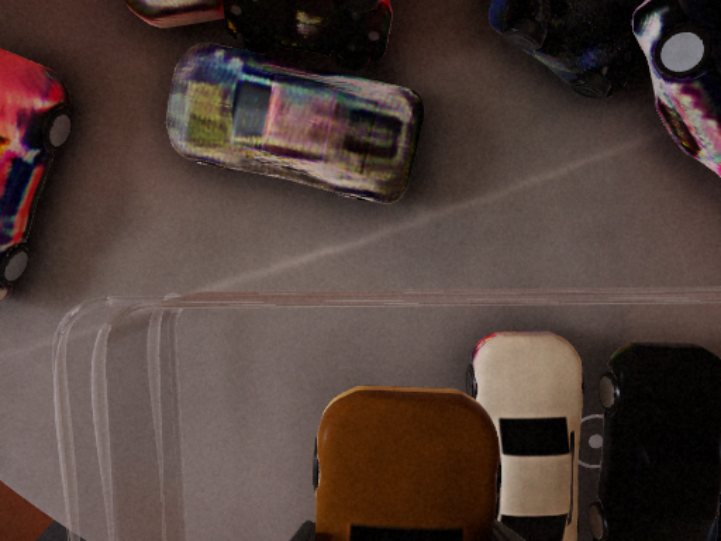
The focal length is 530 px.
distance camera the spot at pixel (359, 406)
9.4 centimetres
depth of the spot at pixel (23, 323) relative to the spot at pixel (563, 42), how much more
2.4 centimetres
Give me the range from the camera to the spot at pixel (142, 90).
14.5 centimetres
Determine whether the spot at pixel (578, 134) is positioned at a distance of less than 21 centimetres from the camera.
yep
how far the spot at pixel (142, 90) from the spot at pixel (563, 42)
11.1 centimetres
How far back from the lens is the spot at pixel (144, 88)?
14.5 centimetres
